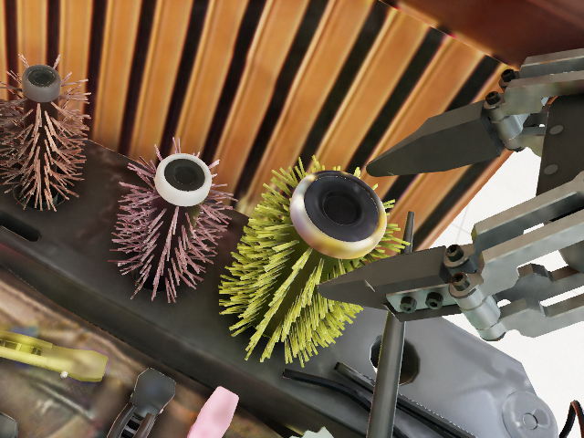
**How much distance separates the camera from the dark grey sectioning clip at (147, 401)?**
Roughly 12.7 inches.

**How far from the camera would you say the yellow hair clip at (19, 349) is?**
Roughly 12.7 inches.

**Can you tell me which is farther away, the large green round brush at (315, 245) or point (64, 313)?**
Point (64, 313).

